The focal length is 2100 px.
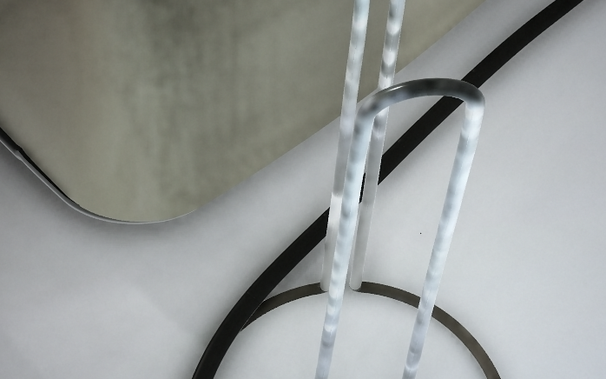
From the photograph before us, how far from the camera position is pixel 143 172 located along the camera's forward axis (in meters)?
0.784

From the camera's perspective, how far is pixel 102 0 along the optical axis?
69.5 centimetres

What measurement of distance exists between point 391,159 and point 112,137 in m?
0.135

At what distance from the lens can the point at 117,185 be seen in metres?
0.793

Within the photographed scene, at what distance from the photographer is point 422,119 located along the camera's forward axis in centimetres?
85.5

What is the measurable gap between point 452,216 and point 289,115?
19.3 centimetres

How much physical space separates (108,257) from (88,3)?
0.162 m

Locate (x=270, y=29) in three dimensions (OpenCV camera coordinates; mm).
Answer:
(-12, -57, 747)

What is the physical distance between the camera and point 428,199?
85.1 centimetres

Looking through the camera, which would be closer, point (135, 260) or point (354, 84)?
point (354, 84)

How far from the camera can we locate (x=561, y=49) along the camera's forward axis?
0.884 metres

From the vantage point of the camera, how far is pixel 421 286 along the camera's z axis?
0.834m

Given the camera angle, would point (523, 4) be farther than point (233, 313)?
Yes

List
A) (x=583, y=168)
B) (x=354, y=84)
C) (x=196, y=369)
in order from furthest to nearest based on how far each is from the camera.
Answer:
(x=583, y=168) > (x=196, y=369) > (x=354, y=84)

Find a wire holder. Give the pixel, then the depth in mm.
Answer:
(381, 101), 557 mm

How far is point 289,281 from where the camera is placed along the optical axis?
0.832m

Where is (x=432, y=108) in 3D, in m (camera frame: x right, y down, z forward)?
(0.053, -0.033, 0.857)

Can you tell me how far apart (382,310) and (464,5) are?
0.129 metres
